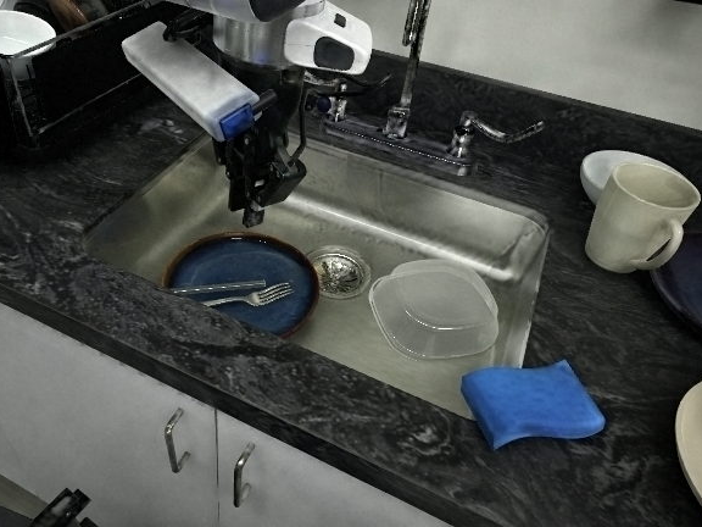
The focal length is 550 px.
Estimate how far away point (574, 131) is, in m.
0.828
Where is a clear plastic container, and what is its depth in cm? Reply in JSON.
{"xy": [423, 300], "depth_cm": 76.2}
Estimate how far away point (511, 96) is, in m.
0.839
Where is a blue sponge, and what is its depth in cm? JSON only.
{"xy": [501, 409], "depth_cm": 50.9}
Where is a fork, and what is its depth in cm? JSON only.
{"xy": [255, 299], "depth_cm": 78.5}
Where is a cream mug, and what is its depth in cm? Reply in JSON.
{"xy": [630, 199], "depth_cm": 61.8}
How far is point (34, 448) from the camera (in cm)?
99.0
